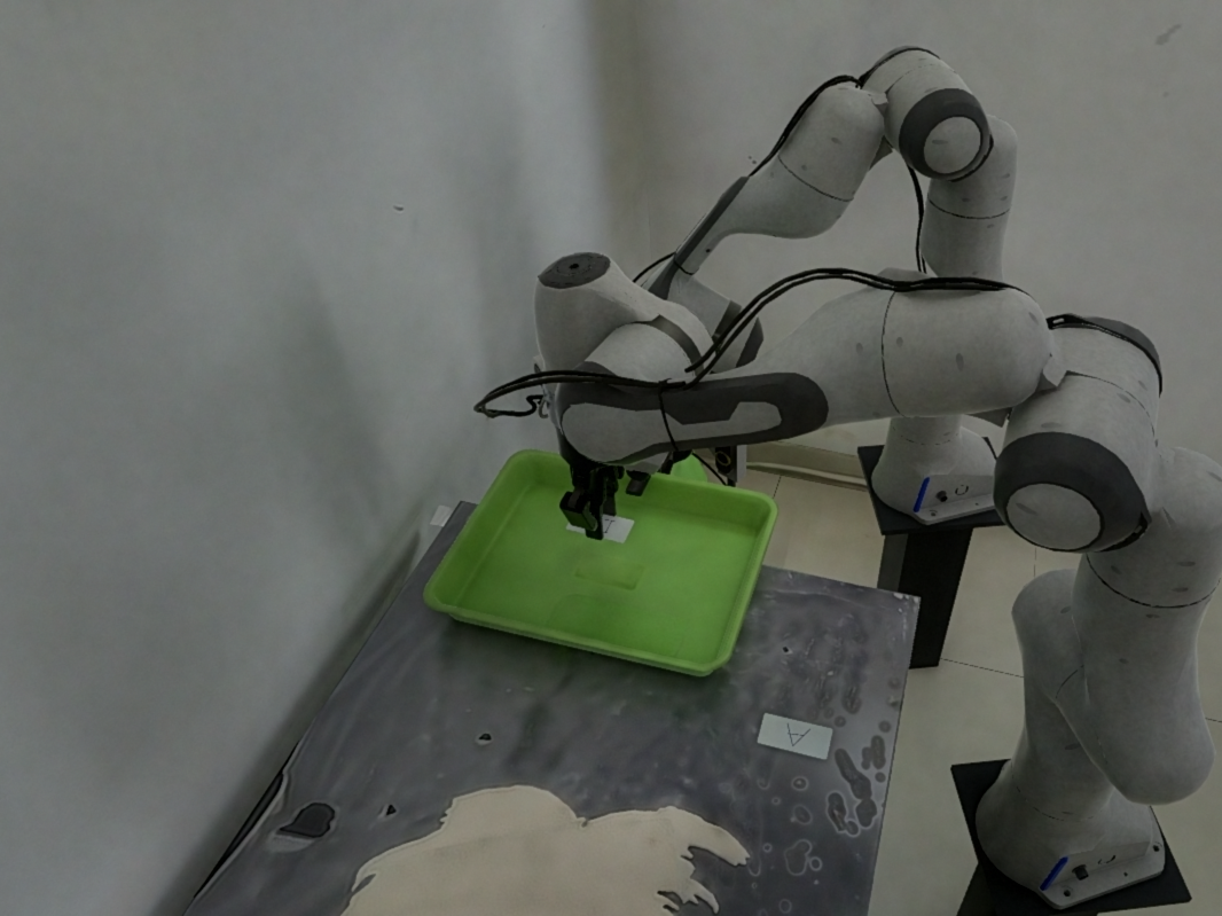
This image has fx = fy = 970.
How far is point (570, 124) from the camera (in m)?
1.49
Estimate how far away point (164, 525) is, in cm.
83.2
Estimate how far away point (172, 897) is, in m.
0.93
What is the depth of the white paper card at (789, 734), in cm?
102.5
